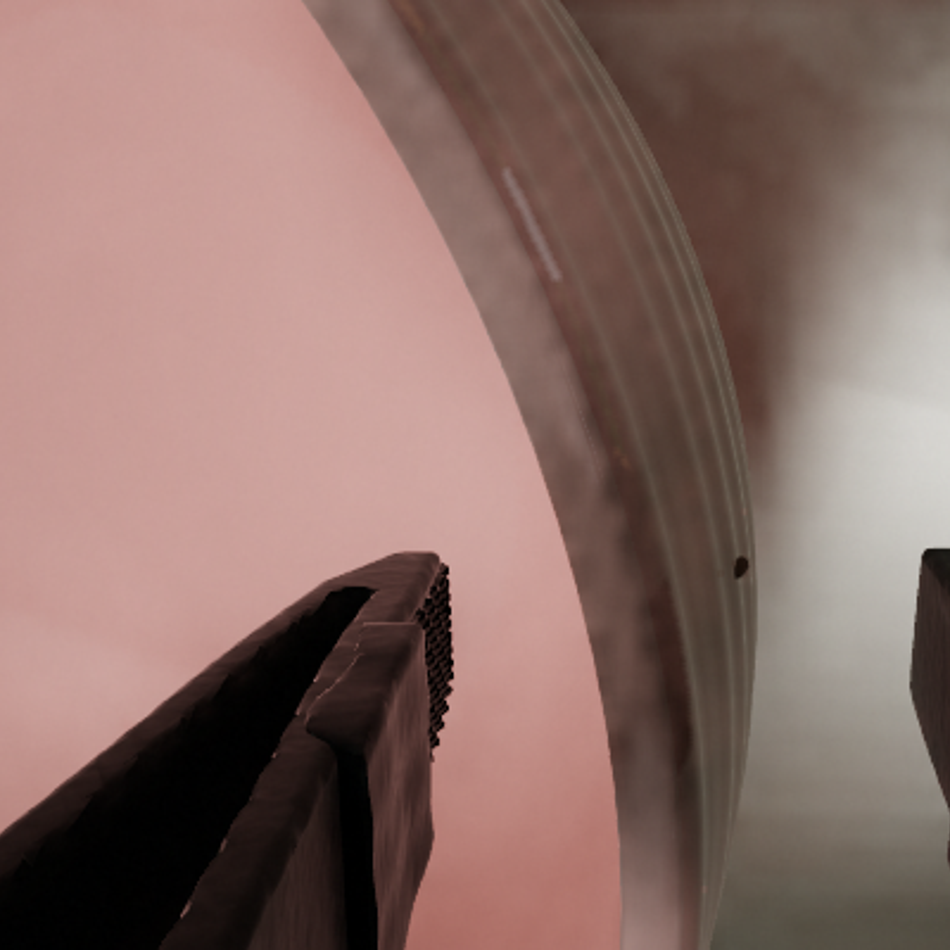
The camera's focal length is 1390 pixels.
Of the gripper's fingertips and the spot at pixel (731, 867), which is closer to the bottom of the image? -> the spot at pixel (731, 867)
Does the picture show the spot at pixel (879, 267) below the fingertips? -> no
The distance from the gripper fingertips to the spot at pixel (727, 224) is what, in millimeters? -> 64 mm
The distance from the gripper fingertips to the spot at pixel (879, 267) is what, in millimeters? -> 60 mm
